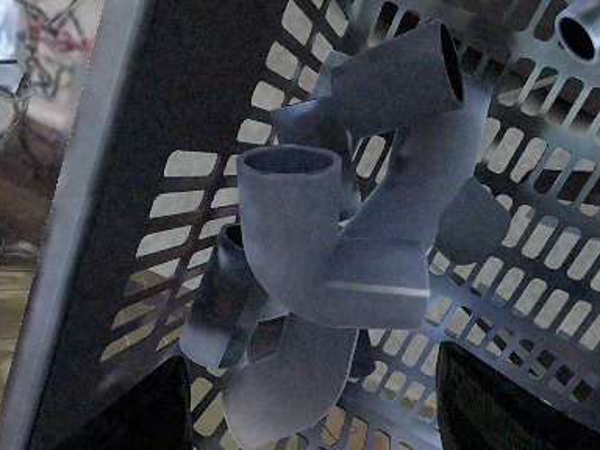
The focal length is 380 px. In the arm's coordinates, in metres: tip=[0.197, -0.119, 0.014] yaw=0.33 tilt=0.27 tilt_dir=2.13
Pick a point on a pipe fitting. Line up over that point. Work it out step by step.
Pipe fitting: pixel (233, 317)
Where the gripper would land: (317, 275)
Gap right in the image: about -0.050 m
Gap up in the image: about -0.034 m
Image right, in the arm's axes = (cos(yaw), sin(yaw)) = (cos(0.33), sin(0.33)) = (0.946, 0.324)
Image up, in the arm's axes = (-sin(yaw), cos(yaw)) = (-0.324, 0.946)
Move = gap right * image right + gap up * image up = -0.050 * (0.946, 0.324) + (-0.034) * (-0.324, 0.946) = (-0.036, -0.048) m
Target = tip + move = (0.197, -0.119) + (-0.036, -0.048) = (0.161, -0.167) m
Length of the move = sqrt((-0.036)^2 + (-0.048)^2) = 0.060 m
Lined up before moving (within 0.02 m)? 0.060 >= 0.02, so no
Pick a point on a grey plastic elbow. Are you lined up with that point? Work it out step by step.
Grey plastic elbow: pixel (282, 233)
Where the gripper would land: (317, 275)
Gap right in the image: about -0.013 m
Gap up in the image: about 0.023 m
Image right, in the arm's axes = (cos(yaw), sin(yaw)) = (cos(0.33), sin(0.33)) = (0.946, 0.324)
Image up, in the arm's axes = (-sin(yaw), cos(yaw)) = (-0.324, 0.946)
Move = gap right * image right + gap up * image up = -0.013 * (0.946, 0.324) + 0.023 * (-0.324, 0.946) = (-0.020, 0.018) m
Target = tip + move = (0.197, -0.119) + (-0.020, 0.018) = (0.177, -0.101) m
Length of the move = sqrt((-0.020)^2 + 0.018^2) = 0.027 m
Lined up (within 0.02 m)? 0.027 >= 0.02, so no
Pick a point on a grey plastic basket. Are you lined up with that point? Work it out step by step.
Grey plastic basket: pixel (111, 172)
Where the gripper would land: (317, 275)
Gap right in the image: about -0.065 m
Gap up in the image: about 0.051 m
Image right, in the arm's axes = (cos(yaw), sin(yaw)) = (cos(0.33), sin(0.33)) = (0.946, 0.324)
Image up, in the arm's axes = (-sin(yaw), cos(yaw)) = (-0.324, 0.946)
Move = gap right * image right + gap up * image up = -0.065 * (0.946, 0.324) + 0.051 * (-0.324, 0.946) = (-0.078, 0.027) m
Target = tip + move = (0.197, -0.119) + (-0.078, 0.027) = (0.119, -0.092) m
Length of the move = sqrt((-0.078)^2 + 0.027^2) = 0.083 m
Lined up (within 0.02 m)? 0.083 >= 0.02, so no
